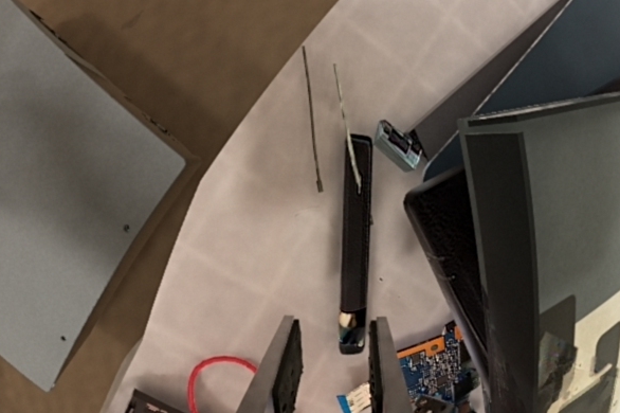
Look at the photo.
In the end effector's frame, what is the left/right and up/down move toward the surface at column 433, row 264 (inches)? Return JSON. Count right and down as positive.
Answer: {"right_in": 1.5, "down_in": -1.1}
For alignment with the surface at column 211, row 361, how much vertical motion in the tool frame does the gripper need (inches)? Return JSON. Positive means down.
Answer: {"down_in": 1.1}
Work out how far left or right the surface at column 211, row 361 is from the claw. Use inches. Return JSON. Positive means right.
Answer: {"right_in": -2.5}
Let me know the depth of the surface at column 211, row 361. Use inches. Return JSON.
Answer: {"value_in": 6.2}
